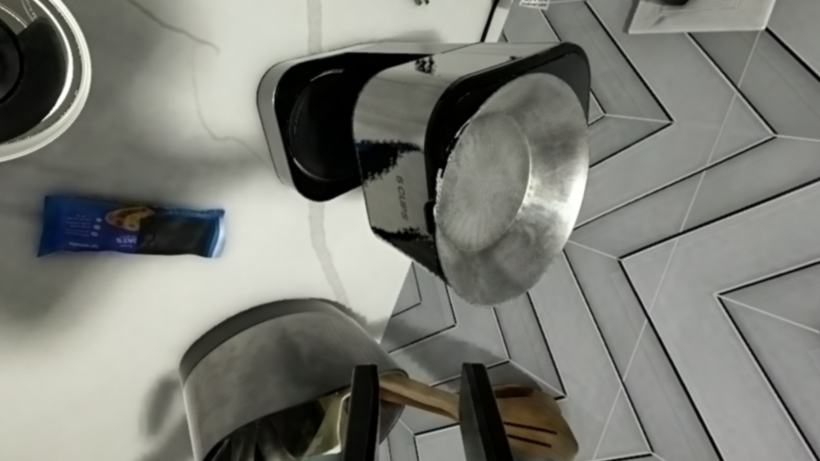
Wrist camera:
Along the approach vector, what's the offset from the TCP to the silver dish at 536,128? 162 mm.
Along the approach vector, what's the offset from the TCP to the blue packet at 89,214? 215 mm.
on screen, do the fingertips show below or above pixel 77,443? Above.
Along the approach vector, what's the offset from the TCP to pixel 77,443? 194 mm.
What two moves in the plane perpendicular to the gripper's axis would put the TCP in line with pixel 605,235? Right by 220 mm; down by 94 mm.
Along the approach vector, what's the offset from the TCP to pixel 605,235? 305 mm.
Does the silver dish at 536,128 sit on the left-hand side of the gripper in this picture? No.
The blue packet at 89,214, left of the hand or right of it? Left.
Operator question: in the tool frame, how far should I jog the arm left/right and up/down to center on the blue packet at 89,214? Left by 250 mm; down by 34 mm.
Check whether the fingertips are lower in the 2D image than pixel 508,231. Yes.
